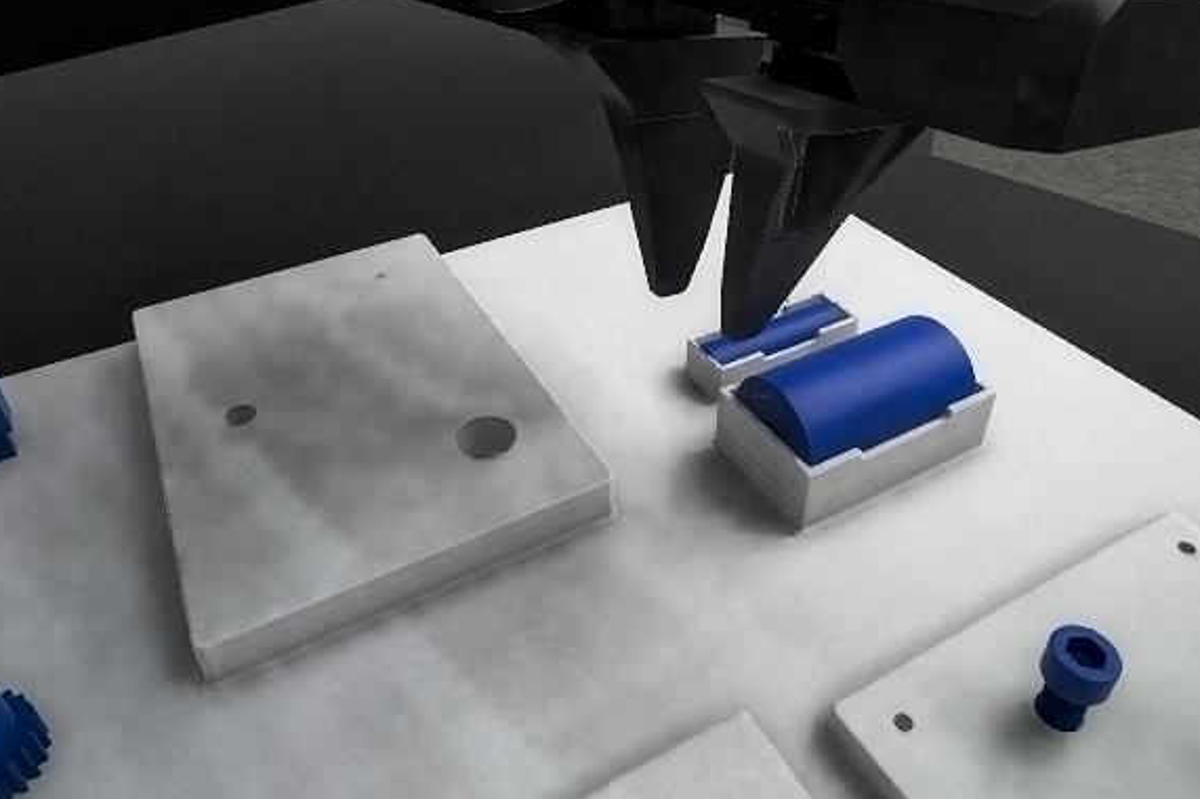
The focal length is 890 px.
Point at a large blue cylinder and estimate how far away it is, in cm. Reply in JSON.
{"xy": [906, 373], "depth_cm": 23.6}
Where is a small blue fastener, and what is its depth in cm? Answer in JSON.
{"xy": [1085, 671], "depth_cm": 16.6}
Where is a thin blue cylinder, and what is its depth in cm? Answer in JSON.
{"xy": [778, 326], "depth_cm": 28.1}
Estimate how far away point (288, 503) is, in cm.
22.6
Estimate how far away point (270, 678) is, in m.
0.201
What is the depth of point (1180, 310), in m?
0.317
